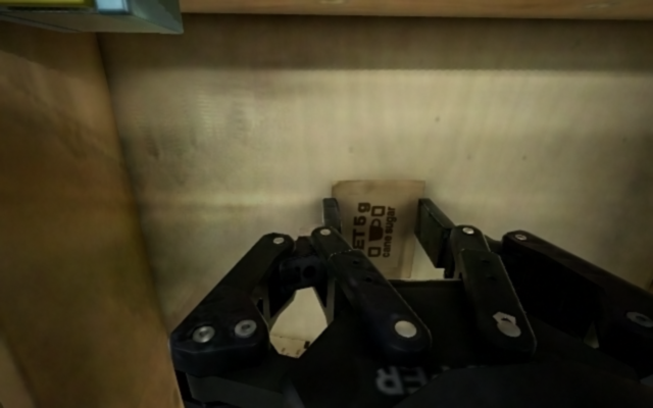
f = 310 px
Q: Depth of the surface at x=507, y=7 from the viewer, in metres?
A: 0.121 metres
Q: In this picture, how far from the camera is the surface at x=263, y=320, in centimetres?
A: 8.1 centimetres
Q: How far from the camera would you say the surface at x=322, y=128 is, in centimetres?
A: 15.4 centimetres
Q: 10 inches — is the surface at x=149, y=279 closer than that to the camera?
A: yep
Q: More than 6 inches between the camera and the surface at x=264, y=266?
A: nope
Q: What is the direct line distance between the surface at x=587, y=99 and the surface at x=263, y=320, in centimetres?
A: 18.3 centimetres
